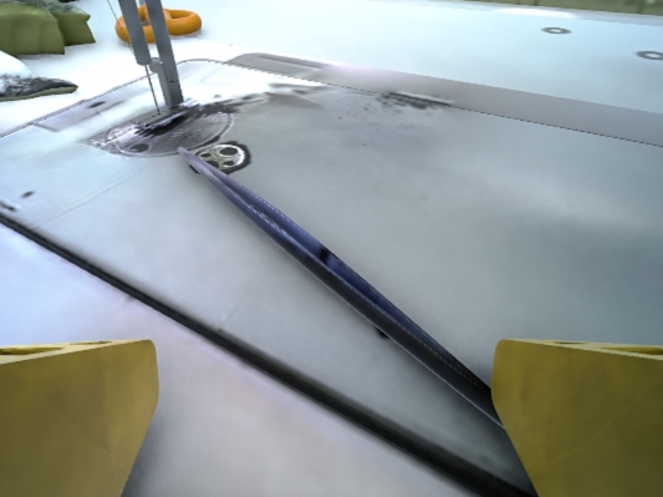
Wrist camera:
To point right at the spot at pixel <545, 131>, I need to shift 111 mm right and 57 mm up.
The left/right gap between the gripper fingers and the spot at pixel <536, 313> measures 60 mm right.
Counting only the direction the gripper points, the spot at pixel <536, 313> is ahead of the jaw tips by 27 mm.
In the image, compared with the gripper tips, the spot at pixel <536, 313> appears higher.
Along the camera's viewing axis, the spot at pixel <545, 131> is 189 mm out.
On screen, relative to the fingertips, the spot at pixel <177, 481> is lower.
